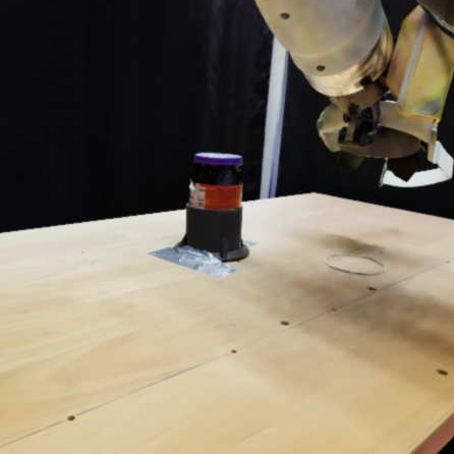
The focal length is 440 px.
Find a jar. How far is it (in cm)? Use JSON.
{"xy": [225, 188], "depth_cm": 56.9}
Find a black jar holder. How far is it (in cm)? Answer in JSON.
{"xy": [207, 231], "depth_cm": 58.2}
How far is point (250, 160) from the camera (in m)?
1.31
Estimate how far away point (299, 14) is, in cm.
33.4
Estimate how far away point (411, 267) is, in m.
0.59
